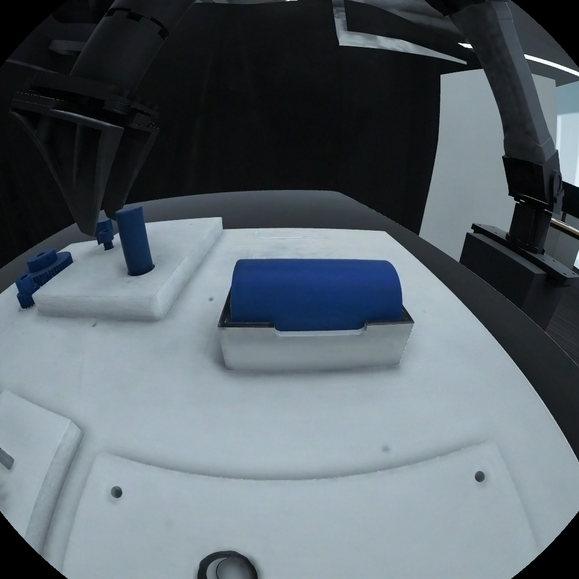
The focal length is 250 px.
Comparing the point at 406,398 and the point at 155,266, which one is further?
the point at 155,266

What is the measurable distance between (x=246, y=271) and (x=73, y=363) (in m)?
0.090

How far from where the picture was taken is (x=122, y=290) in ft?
0.354

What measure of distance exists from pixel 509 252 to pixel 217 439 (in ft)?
1.259

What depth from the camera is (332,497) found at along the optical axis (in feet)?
0.135

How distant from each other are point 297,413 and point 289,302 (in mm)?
35

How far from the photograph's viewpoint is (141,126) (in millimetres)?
127

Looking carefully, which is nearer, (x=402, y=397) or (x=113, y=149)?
(x=402, y=397)

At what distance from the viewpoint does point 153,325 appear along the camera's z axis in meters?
0.107

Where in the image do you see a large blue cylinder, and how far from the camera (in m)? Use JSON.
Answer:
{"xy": [290, 306], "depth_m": 0.079}

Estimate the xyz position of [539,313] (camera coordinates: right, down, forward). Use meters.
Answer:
(0.357, 0.034, 0.231)

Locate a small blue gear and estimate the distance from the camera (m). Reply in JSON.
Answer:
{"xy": [26, 299], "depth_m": 0.109}

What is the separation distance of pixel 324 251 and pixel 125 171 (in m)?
0.175

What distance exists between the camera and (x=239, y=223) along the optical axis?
0.939ft

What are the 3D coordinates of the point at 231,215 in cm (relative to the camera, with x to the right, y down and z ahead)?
(-7.9, -10.1, 32.5)

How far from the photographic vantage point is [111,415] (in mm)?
63

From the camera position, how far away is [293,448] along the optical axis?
6.1 centimetres

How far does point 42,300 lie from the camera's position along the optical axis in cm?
10.2

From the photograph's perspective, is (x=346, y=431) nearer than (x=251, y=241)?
Yes
